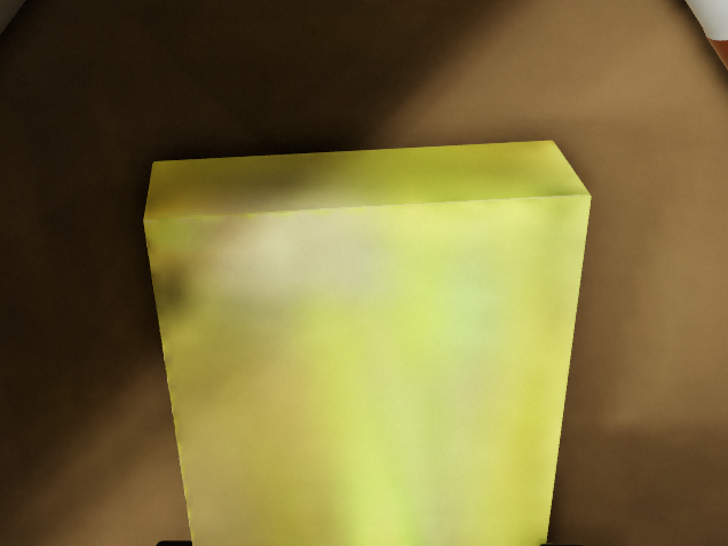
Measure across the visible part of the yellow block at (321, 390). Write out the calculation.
Real size ≈ 5.0 cm
Opposite edges: (170, 399), (567, 377)
Size in pixels = sqrt((567 - 170)^2 + (399 - 377)^2) = 398 px
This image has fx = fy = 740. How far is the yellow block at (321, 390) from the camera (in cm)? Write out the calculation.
Distance from the camera = focal length * real size / size in pixels = 740 * 5.0 / 398 = 9.3 cm
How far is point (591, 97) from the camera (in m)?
0.103
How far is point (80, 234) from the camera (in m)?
0.107
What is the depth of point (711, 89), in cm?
10.4
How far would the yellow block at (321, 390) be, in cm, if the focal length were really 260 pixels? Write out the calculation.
Distance from the camera = focal length * real size / size in pixels = 260 * 5.0 / 398 = 3.3 cm
